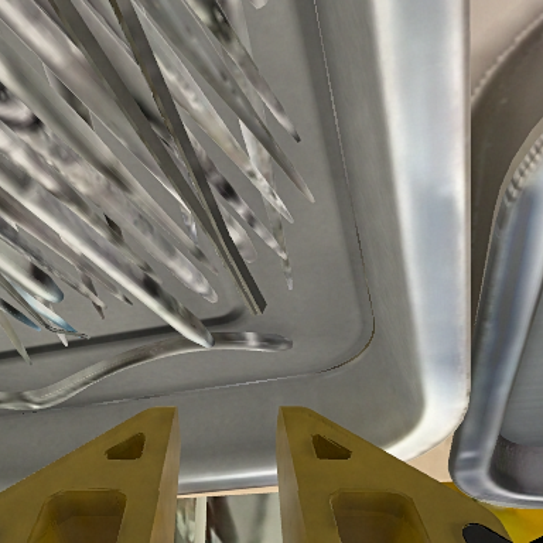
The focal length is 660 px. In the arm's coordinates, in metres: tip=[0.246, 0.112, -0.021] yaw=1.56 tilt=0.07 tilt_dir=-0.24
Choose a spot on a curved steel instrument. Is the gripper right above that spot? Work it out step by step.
Curved steel instrument: pixel (242, 338)
Spot straight below the gripper: (231, 257)
Error right in the picture ≈ 0.003 m
Error up in the picture ≈ -0.045 m
Picture right, in the arm's axes = (cos(yaw), sin(yaw)) = (cos(1.56), sin(1.56)) = (0.011, 1.000)
Picture up, in the arm's axes = (-sin(yaw), cos(yaw)) = (-1.000, 0.011)
Move = error right × picture right + error up × picture up = 0.003 × (0.011, 1.000) + (-0.045) × (-1.000, 0.011) = (0.045, 0.003) m
New position = tip + move = (0.246, 0.112) + (0.045, 0.003) = (0.291, 0.115) m
Length of the move = √(0.045² + 0.003²) = 0.045 m
Lined up (within 0.02 m)? 0.045 ≥ 0.02, so no
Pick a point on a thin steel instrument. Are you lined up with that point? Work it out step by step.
Thin steel instrument: pixel (178, 79)
Spot straight below the gripper: (231, 257)
Error right in the picture ≈ -0.008 m
Error up in the picture ≈ 0.040 m
Picture right, in the arm's axes = (cos(yaw), sin(yaw)) = (cos(1.56), sin(1.56)) = (0.011, 1.000)
Picture up, in the arm's axes = (-sin(yaw), cos(yaw)) = (-1.000, 0.011)
Move = error right × picture right + error up × picture up = -0.008 × (0.011, 1.000) + 0.040 × (-1.000, 0.011) = (-0.040, -0.008) m
New position = tip + move = (0.246, 0.112) + (-0.040, -0.008) = (0.206, 0.104) m
Length of the move = √((-0.040)² + (-0.008)²) = 0.041 m
Lined up (within 0.02 m)? 0.041 ≥ 0.02, so no
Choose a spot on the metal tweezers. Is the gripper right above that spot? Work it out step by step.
Metal tweezers: pixel (143, 50)
Spot straight below the gripper: (231, 257)
Error right in the picture ≈ -0.014 m
Error up in the picture ≈ 0.048 m
Picture right, in the arm's axes = (cos(yaw), sin(yaw)) = (cos(1.56), sin(1.56)) = (0.011, 1.000)
Picture up, in the arm's axes = (-sin(yaw), cos(yaw)) = (-1.000, 0.011)
Move = error right × picture right + error up × picture up = -0.014 × (0.011, 1.000) + 0.048 × (-1.000, 0.011) = (-0.048, -0.013) m
New position = tip + move = (0.246, 0.112) + (-0.048, -0.013) = (0.198, 0.099) m
Length of the move = √((-0.048)² + (-0.013)²) = 0.050 m
Lined up (within 0.02 m)? 0.050 ≥ 0.02, so no
